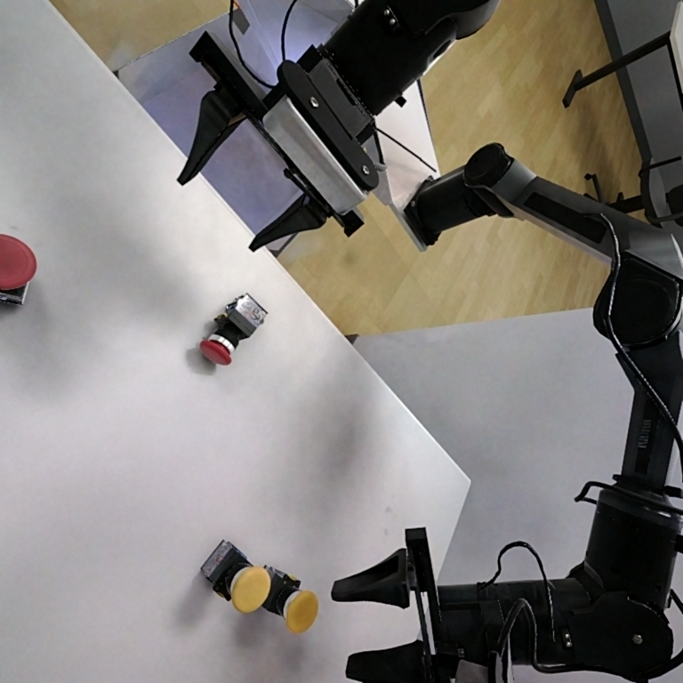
[request] What's nearer the camera in this picture, the point at 654,631 or the yellow button at 225,562? Reply in plain English.
[reply] The point at 654,631 is closer.
[request] Compare the depth of the point at 379,600 and the point at 610,368; which is closer to the camera? Reply in plain English.
[reply] The point at 379,600 is closest.
[request] How far into the scene is the point at 598,204, counting from the camera? Reply in plain English.
[reply] That's 409 millimeters.
[request] Please estimate how far the point at 372,109 lies from the yellow button at 225,562. Reply in plain English.
[reply] It's about 419 millimeters.
[request] Could you check which is nearer to the camera, the point at 280,126 or the point at 490,163? Reply in plain English.
[reply] It's the point at 280,126.
[request] How far from the point at 610,368 is the point at 654,631? Reply in plain English.
[reply] roughly 515 millimeters
